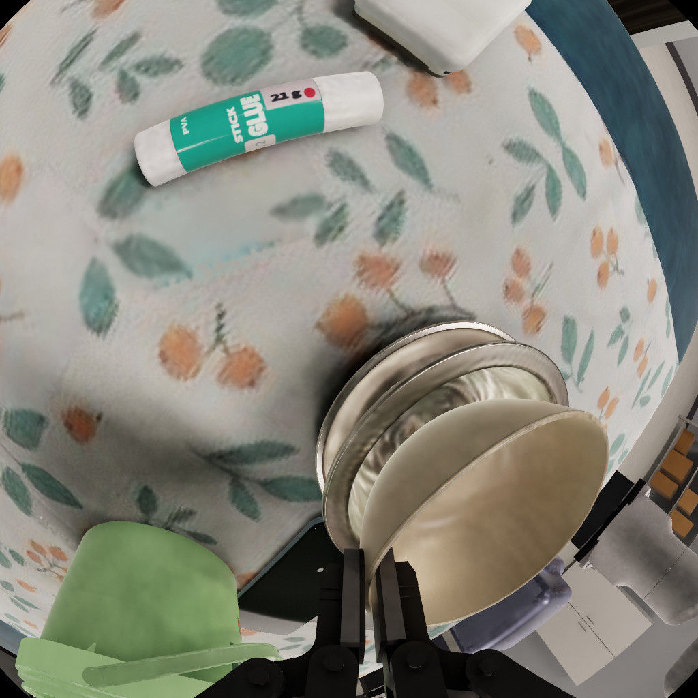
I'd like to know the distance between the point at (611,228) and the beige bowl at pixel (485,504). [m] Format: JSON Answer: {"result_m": 0.210}
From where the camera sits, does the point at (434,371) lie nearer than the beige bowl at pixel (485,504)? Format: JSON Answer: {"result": true}
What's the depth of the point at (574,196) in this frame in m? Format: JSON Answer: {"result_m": 0.157}
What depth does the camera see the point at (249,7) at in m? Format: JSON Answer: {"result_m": 0.086}
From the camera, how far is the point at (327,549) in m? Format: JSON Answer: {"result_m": 0.181}
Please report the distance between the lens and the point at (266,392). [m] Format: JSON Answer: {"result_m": 0.147}
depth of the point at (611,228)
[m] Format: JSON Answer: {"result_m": 0.172}
